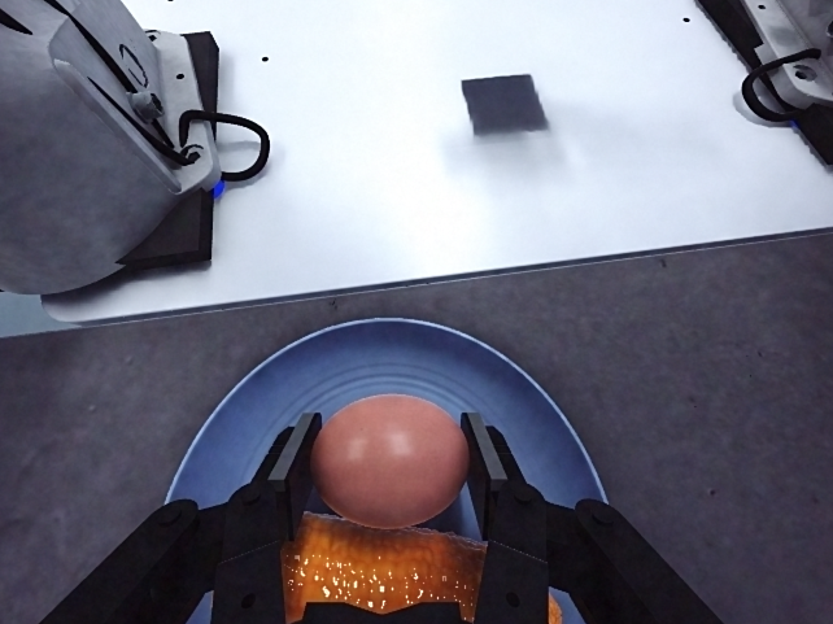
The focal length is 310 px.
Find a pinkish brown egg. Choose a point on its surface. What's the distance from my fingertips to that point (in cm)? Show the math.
Where the fingertips would meet: at (391, 436), depth ≈ 13.0 cm
Pinkish brown egg: at (389, 483), depth ≈ 9.7 cm
Forward = object depth - fingertip depth = 9.7 - 13.0 = -3.3 cm
Right of the fingertips ≈ 0.0 cm
Down from the fingertips ≈ -0.1 cm
Total distance = √(forward² + right² + down²) = √((-3.3)² + 0.0² + (-0.1)²) = 3.3 cm
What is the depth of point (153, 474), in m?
0.168
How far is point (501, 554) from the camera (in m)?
0.066
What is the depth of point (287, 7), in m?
0.294
